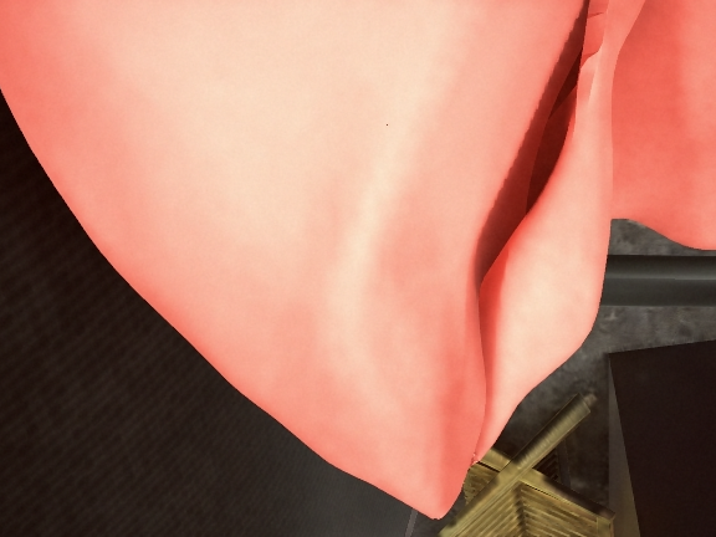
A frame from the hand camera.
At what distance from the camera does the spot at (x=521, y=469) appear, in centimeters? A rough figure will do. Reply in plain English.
Along the camera's viewing axis, the spot at (x=521, y=469) is 162 centimeters out.
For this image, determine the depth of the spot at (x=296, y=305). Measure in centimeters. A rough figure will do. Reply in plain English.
The camera sees the spot at (x=296, y=305) at a depth of 11 centimeters.
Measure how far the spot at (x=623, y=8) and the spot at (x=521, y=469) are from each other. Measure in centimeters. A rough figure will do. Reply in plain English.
The actual distance between the spot at (x=623, y=8) and the spot at (x=521, y=469) is close to 154 centimeters.
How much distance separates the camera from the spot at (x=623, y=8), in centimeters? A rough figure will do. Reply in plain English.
The spot at (x=623, y=8) is at a depth of 14 centimeters.
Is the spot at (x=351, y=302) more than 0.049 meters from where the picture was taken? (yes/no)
yes
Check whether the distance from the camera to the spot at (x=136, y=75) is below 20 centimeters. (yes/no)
yes
